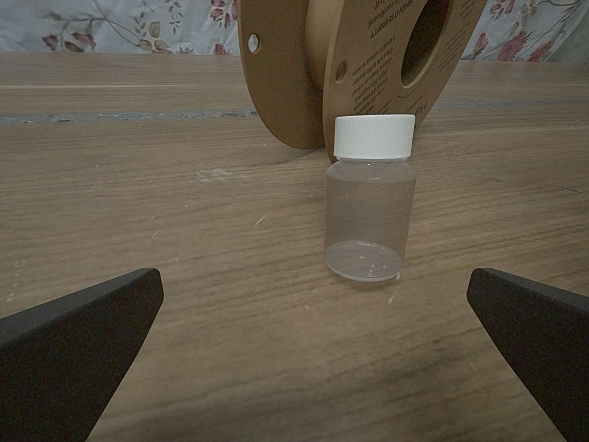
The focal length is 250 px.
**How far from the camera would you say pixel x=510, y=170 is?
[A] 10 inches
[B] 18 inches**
[A] 10 inches

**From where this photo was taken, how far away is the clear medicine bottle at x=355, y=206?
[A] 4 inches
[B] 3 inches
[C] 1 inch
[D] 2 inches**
[A] 4 inches

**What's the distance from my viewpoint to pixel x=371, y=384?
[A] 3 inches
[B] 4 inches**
[B] 4 inches

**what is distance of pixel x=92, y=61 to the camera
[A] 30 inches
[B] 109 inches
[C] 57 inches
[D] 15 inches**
[D] 15 inches

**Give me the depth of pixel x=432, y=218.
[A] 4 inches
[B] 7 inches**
[B] 7 inches

